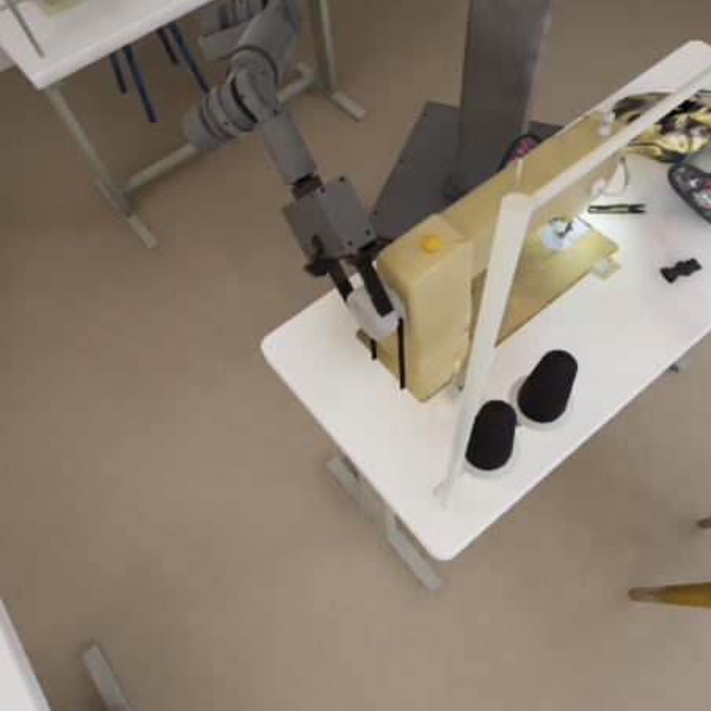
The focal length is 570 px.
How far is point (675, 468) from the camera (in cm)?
155.2
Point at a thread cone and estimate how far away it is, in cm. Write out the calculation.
Position in the image: (546, 383)
Opposite edges: (525, 378), (571, 392)
Span in pixels = √((571 − 525)² + (392 − 378)²) = 48 px
Actual span ≈ 5.7 cm
Depth = focal length × actual span ÷ span in pixels = 570 × 5.7 ÷ 48 = 67.7 cm
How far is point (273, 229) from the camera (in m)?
2.069
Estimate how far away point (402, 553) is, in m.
1.481
